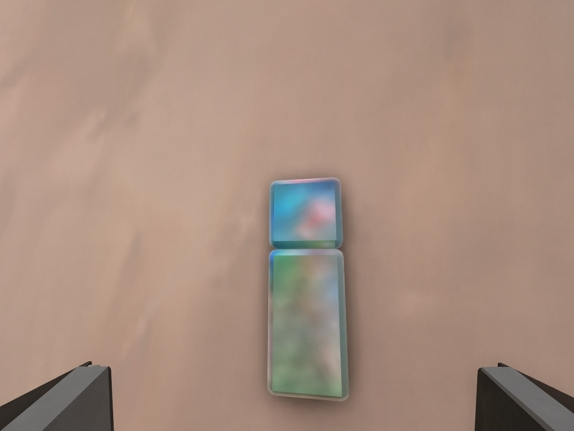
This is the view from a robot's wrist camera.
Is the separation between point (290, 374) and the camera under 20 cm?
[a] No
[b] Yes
b
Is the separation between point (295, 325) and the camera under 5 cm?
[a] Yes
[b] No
b
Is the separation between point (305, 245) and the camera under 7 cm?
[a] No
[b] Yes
a
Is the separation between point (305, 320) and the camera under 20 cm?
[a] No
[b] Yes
b
